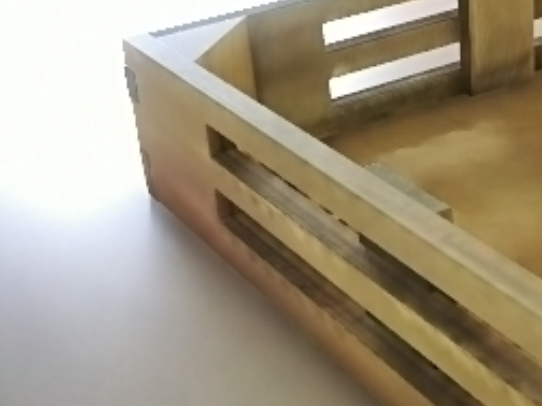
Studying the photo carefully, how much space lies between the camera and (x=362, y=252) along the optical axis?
10.42 inches

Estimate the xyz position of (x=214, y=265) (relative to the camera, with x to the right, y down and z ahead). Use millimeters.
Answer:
(-17, 19, 340)

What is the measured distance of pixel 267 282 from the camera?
31.2 centimetres

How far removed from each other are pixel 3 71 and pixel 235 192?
0.792ft

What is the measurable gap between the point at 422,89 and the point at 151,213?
0.372 feet

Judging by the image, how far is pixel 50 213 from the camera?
385mm

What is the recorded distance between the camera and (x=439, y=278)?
22.5 centimetres

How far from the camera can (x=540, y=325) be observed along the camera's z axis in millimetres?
197

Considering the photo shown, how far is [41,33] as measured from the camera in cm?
56.9

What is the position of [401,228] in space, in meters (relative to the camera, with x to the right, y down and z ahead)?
(0.027, 0.005, 0.234)

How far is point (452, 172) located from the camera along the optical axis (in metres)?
0.367

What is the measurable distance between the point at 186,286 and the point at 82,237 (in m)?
0.052

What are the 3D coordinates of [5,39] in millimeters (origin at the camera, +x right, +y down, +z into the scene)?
(-128, -79, 565)

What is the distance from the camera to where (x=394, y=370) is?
10.08 inches

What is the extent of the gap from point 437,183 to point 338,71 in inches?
2.44

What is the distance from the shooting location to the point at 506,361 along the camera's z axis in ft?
0.717

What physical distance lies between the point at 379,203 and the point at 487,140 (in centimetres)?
15.4
